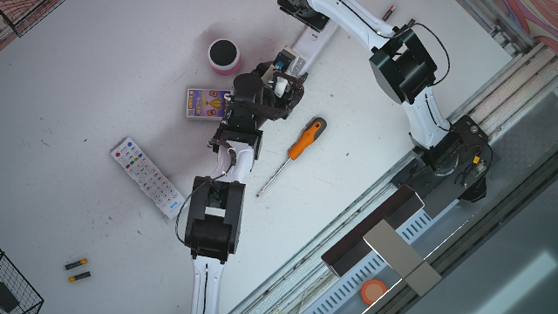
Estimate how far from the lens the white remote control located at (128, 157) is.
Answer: 3.66 m
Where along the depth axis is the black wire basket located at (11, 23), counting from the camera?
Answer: 3.27 m
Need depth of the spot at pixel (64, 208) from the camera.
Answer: 3.66 m
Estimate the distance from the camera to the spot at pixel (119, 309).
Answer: 3.61 m
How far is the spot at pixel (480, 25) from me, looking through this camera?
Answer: 3.72 m
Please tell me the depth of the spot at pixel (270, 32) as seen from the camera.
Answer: 3.72 m
